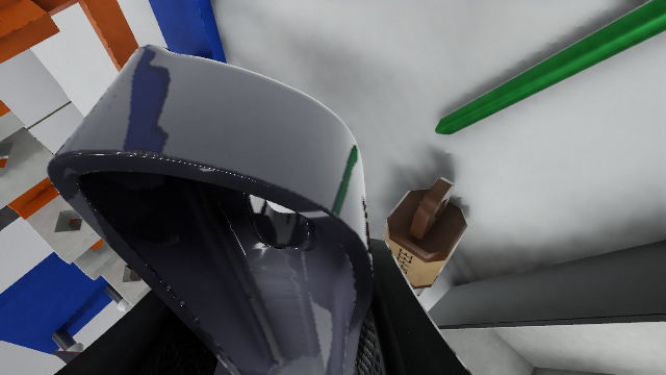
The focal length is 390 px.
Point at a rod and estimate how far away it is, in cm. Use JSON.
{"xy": [564, 68], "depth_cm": 12.8}
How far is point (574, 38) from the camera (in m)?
0.130
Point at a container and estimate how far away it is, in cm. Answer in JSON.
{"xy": [427, 240], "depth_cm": 21.8}
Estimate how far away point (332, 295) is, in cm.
7.9
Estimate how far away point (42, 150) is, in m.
0.130
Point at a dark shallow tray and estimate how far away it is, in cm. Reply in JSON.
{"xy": [173, 183], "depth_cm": 5.2}
